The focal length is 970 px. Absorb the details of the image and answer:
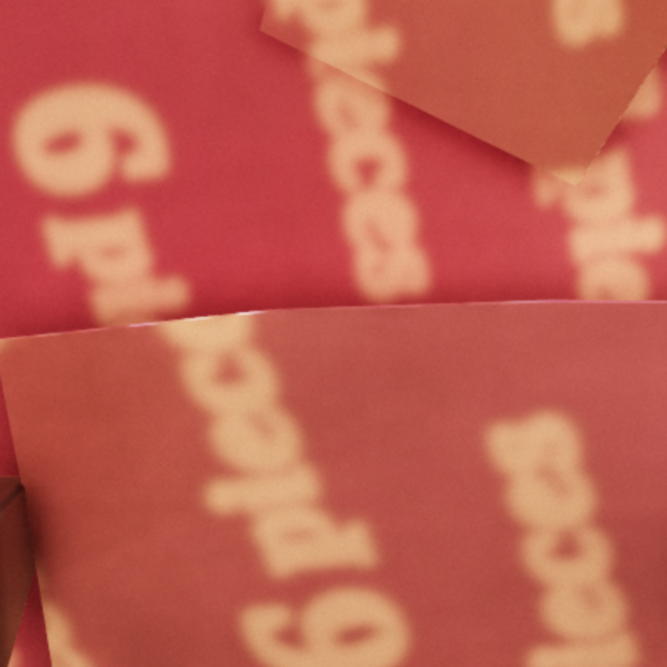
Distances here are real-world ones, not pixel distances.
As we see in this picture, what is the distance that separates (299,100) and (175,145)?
0.054 feet

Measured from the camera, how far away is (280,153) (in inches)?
4.80

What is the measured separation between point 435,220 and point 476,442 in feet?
0.112

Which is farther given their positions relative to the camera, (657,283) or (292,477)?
(657,283)

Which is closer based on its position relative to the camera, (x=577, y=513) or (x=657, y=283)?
(x=577, y=513)

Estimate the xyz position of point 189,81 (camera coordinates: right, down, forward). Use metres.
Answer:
(-0.018, -0.031, 0.119)

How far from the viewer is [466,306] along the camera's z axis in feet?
0.325

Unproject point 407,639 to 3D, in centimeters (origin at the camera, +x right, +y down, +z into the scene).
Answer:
(0.8, 3.5, 11.1)

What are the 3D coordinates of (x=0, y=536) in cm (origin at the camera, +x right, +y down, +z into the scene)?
(-3.3, 2.0, 9.5)

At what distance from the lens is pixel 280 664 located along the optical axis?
0.112 metres

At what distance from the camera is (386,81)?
12.0cm

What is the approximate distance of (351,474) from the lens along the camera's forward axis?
0.343 feet

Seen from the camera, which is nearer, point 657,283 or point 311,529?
point 311,529

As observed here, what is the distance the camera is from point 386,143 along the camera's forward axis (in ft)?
0.404

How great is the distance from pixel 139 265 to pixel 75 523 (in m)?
0.035

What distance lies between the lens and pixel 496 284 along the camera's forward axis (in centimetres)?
12.8

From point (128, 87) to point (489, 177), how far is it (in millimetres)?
47

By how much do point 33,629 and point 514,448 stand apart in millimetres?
73

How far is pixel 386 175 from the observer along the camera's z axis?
0.406ft

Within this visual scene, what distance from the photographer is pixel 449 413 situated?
0.103 meters

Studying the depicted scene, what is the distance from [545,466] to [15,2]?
0.269 ft
